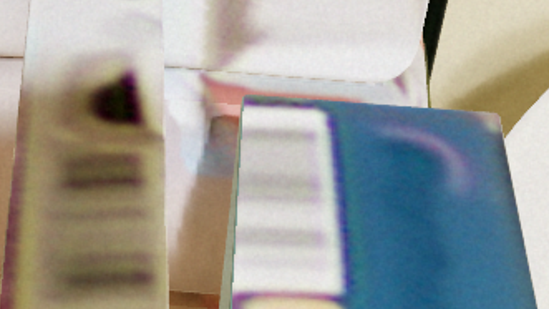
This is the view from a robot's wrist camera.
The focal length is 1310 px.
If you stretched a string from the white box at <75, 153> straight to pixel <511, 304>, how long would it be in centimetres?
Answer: 5.9
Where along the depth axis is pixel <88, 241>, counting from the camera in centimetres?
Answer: 15.0
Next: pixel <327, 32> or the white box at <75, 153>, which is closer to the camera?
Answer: white box at <75, 153>
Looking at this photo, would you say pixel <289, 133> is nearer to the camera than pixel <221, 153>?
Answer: Yes.
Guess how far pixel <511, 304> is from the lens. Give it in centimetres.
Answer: 17.2
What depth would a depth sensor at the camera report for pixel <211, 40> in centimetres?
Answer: 23.0
